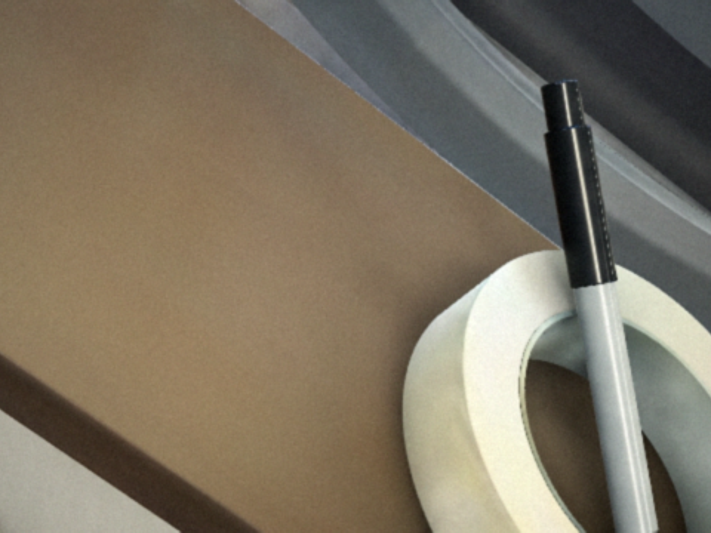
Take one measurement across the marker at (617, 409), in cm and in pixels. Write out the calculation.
Physical size: about 1.0 cm
Endpoints: (595, 413), (636, 406)
Apparent size = sqrt((636 - 595)^2 + (413 - 406)^2) = 42 px
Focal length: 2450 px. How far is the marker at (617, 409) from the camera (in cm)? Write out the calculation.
Depth = focal length * physical size / apparent size = 2450 * 1.0 / 42 = 58.3 cm
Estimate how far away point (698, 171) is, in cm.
142.6
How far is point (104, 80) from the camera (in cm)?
58.9
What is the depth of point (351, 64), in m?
1.360
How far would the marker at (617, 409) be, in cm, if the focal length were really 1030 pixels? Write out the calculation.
Depth = focal length * physical size / apparent size = 1030 * 1.0 / 42 = 24.5 cm
